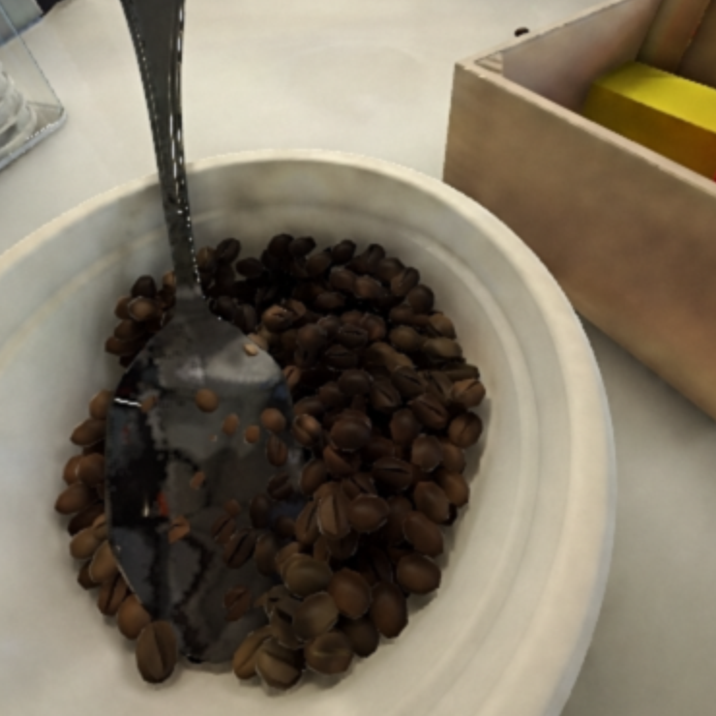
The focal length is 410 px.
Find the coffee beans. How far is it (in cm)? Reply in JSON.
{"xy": [345, 507], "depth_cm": 9.0}
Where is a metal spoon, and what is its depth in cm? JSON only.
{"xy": [206, 358], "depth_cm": 12.0}
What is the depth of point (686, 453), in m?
0.122
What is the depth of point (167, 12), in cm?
13.7
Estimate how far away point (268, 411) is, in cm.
11.5
